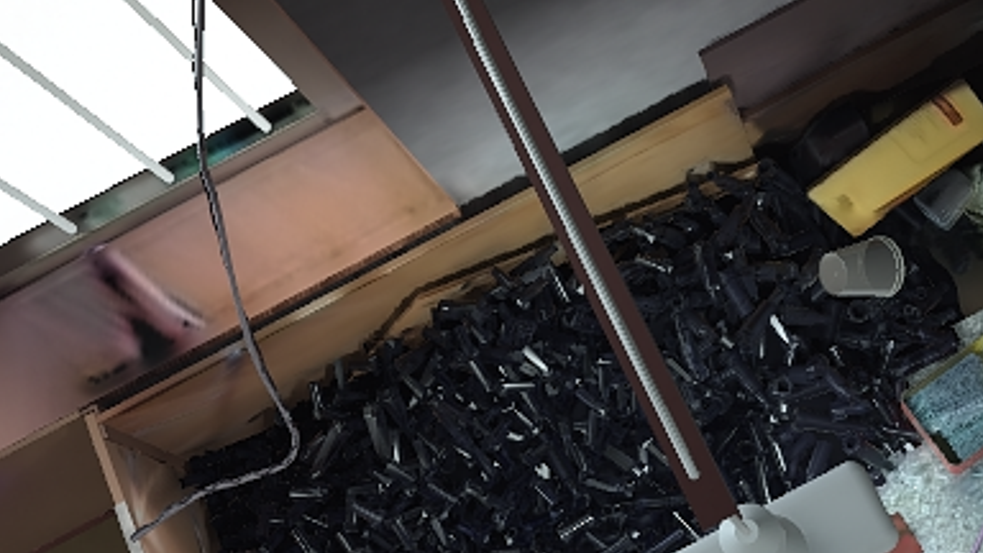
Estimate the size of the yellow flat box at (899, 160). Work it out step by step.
True size ≈ 20.1 cm
Edges: (829, 214), (979, 100)
Apparent size = √((979 - 829)² + (214 - 100)²) = 188 px
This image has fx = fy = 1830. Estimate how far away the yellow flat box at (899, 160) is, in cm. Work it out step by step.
Distance = focal length × true size / apparent size = 1830 × 20.1 / 188 = 195.7 cm
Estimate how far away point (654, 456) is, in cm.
193.7
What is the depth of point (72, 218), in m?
1.86
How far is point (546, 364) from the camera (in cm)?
189.1
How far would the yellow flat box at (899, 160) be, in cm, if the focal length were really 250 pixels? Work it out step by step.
Distance = focal length × true size / apparent size = 250 × 20.1 / 188 = 26.7 cm
